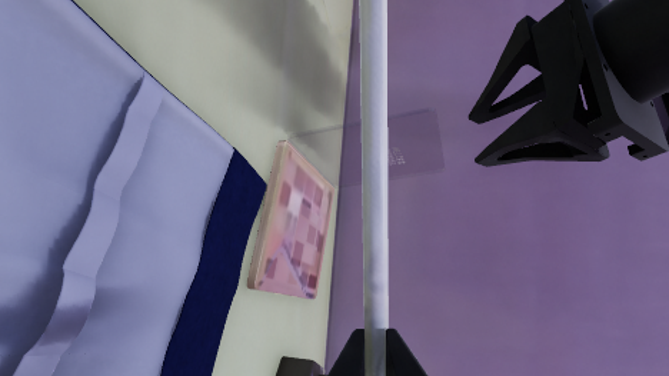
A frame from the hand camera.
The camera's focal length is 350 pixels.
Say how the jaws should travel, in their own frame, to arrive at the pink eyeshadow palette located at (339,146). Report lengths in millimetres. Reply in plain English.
25 mm to the left, 19 mm up and 202 mm forward in the gripper frame.

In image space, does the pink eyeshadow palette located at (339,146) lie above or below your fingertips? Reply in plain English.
The pink eyeshadow palette located at (339,146) appears above the fingertips in the picture.

